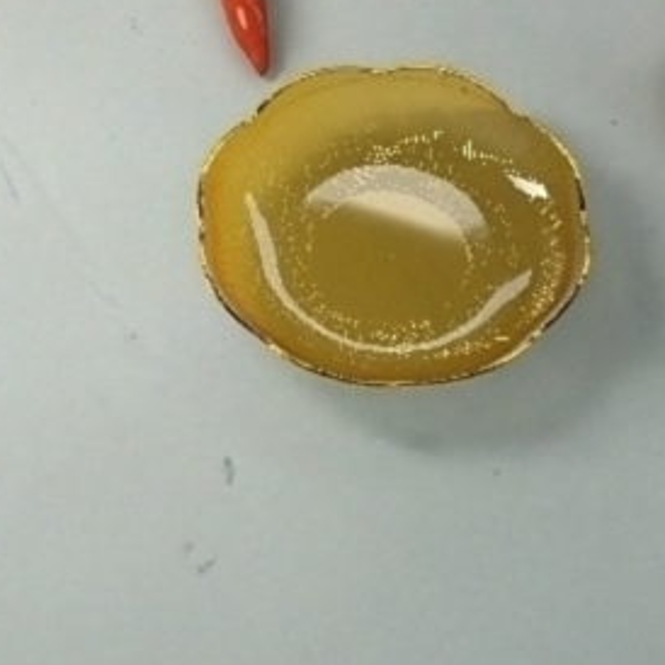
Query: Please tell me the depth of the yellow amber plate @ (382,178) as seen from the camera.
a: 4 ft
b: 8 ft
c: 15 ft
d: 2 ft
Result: b
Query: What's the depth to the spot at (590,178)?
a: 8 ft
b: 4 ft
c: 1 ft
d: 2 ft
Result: a
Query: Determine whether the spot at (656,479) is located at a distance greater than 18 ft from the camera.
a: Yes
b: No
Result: b
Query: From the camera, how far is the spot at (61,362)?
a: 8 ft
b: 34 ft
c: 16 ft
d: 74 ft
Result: a
